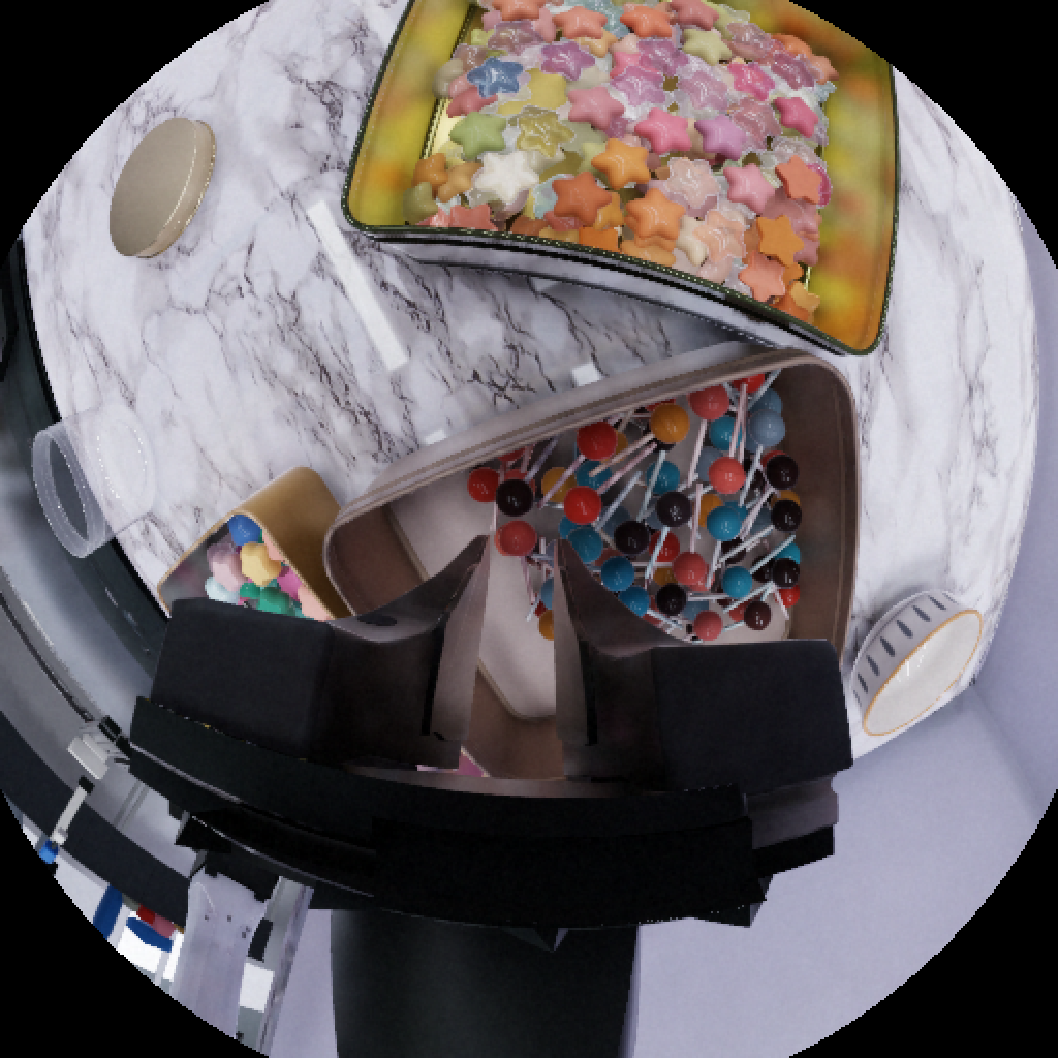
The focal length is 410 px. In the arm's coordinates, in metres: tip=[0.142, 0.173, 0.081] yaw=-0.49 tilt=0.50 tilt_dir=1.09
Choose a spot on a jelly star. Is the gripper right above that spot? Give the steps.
Jelly star: pixel (635, 91)
Spot straight below the gripper: (523, 514)
Offset right in the image ≈ 0.032 m
Offset up in the image ≈ 0.161 m
Image right, in the arm's axes = (cos(yaw), sin(yaw)) = (cos(-0.49), sin(-0.49)) = (0.882, -0.471)
Image up, in the arm's axes = (-sin(yaw), cos(yaw)) = (0.471, 0.882)
Move = offset right × image right + offset up × image up = 0.032 × (0.882, -0.471) + 0.161 × (0.471, 0.882) = (0.104, 0.127) m
New position = tip + move = (0.142, 0.173) + (0.104, 0.127) = (0.246, 0.300) m
Distance to move = √(0.104² + 0.127²) = 0.164 m
Lined up (within 0.02 m)? 0.164 ≥ 0.02, so no
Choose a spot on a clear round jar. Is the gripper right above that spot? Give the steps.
Clear round jar: pixel (94, 447)
Spot straight below the gripper: (523, 514)
Offset right in the image ≈ -0.232 m
Offset up in the image ≈ 0.037 m
Image right, in the arm's axes = (cos(yaw), sin(yaw)) = (cos(-0.49), sin(-0.49)) = (0.882, -0.471)
Image up, in the arm's axes = (-sin(yaw), cos(yaw)) = (0.471, 0.882)
Move = offset right × image right + offset up × image up = -0.232 × (0.882, -0.471) + 0.037 × (0.471, 0.882) = (-0.187, 0.142) m
New position = tip + move = (0.142, 0.173) + (-0.187, 0.142) = (-0.045, 0.315) m
Distance to move = √((-0.187)² + 0.142²) = 0.235 m
Lined up (within 0.02 m)? 0.235 ≥ 0.02, so no
